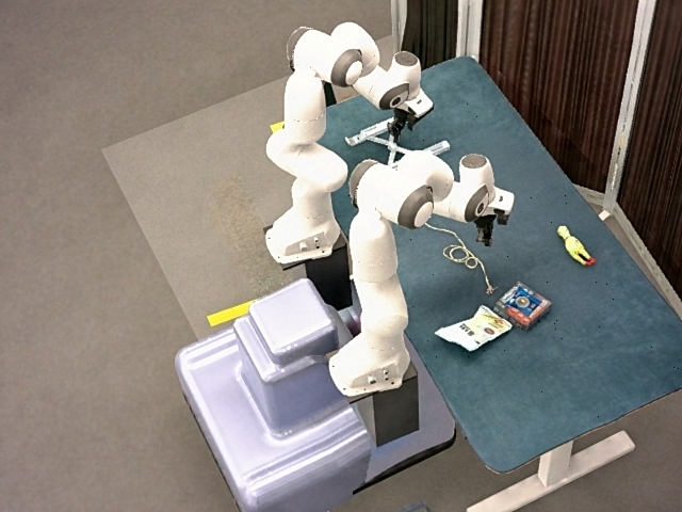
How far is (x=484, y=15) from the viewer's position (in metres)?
4.098

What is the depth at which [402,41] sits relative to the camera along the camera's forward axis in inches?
188.48

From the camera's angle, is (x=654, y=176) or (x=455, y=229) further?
(x=654, y=176)

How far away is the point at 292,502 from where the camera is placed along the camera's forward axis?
358.7 cm

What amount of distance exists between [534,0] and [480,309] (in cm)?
114.6

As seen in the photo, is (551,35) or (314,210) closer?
(314,210)

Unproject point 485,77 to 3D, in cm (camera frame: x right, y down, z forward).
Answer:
(48.0, -59.4, 399.4)

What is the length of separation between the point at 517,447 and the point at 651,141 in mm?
1355

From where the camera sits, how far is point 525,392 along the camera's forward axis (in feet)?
10.718

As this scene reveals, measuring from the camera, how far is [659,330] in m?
3.358

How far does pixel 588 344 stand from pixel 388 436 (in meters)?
0.653

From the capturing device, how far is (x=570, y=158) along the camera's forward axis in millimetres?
4428

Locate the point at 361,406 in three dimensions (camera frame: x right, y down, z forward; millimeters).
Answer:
(62, 447, 3558)

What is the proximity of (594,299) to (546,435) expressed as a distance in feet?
1.538

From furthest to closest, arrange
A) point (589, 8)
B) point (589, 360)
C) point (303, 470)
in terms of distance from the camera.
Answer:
point (589, 8) → point (303, 470) → point (589, 360)

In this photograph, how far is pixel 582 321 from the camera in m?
3.391

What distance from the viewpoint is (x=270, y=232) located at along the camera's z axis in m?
3.641

